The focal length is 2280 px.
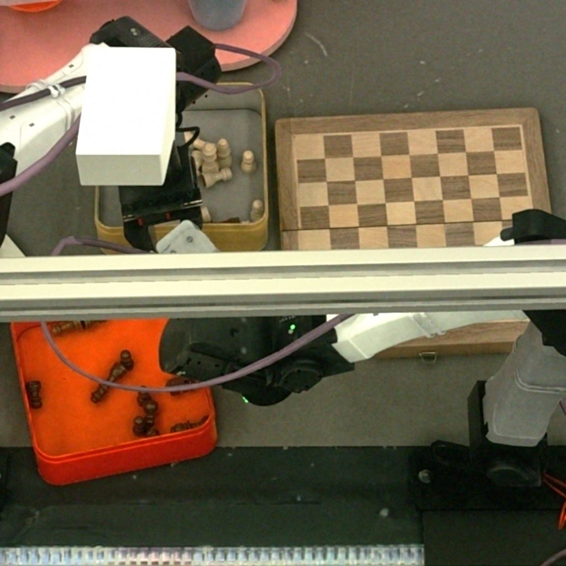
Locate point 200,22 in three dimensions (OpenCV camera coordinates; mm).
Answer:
(-92, -291, 2549)

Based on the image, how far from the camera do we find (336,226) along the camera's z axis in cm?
243.6

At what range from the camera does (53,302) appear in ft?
4.479

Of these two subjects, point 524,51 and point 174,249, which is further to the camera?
point 524,51

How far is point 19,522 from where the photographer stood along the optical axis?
2.297 meters

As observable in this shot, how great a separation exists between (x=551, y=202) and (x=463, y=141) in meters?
0.117

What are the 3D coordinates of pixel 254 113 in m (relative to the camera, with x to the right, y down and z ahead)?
(-0.032, -0.188, 2.532)

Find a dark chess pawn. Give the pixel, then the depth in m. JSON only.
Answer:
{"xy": [35, 388], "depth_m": 2.353}

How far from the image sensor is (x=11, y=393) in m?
2.373

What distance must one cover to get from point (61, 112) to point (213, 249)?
0.616 feet

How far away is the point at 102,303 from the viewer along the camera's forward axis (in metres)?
1.368

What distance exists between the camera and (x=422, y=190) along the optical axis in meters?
2.457

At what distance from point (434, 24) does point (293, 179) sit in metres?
0.277

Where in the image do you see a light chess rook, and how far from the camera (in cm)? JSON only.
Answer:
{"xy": [209, 182], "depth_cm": 247.3}

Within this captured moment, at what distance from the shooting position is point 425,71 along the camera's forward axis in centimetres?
256.5

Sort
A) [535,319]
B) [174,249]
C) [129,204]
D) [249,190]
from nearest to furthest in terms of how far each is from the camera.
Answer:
[535,319], [174,249], [129,204], [249,190]

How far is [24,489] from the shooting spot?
7.602ft

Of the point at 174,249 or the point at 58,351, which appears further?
the point at 174,249

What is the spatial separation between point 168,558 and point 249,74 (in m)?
0.587
